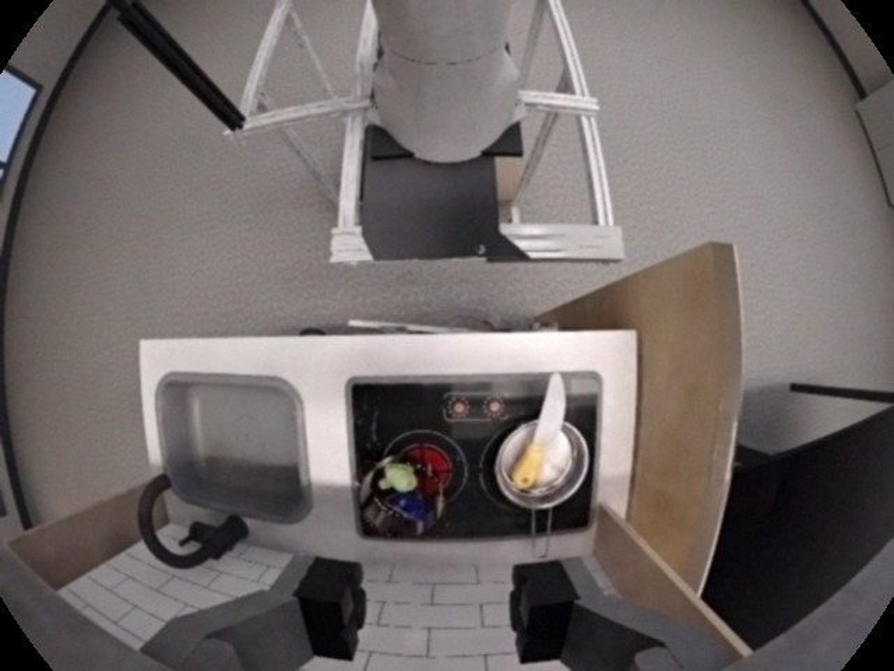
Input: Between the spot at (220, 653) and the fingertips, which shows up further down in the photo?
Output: the spot at (220, 653)
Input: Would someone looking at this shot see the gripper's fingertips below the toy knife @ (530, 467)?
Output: yes
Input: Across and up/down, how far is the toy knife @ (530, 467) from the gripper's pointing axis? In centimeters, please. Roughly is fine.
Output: right: 9cm / down: 7cm
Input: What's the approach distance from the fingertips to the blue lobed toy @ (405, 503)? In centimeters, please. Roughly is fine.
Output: 26cm
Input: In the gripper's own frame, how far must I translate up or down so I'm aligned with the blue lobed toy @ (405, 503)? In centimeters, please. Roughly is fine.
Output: down: 10cm
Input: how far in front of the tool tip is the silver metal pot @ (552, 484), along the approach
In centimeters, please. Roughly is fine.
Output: 29cm
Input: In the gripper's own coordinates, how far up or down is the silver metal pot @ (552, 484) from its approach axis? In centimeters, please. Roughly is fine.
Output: down: 10cm
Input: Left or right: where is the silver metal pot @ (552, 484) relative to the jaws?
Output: right
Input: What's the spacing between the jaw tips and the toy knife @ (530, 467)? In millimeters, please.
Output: 295mm
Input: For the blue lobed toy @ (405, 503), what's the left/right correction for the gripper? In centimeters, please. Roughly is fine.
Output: left: 4cm
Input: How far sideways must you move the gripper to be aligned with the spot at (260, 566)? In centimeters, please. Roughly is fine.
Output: left: 22cm
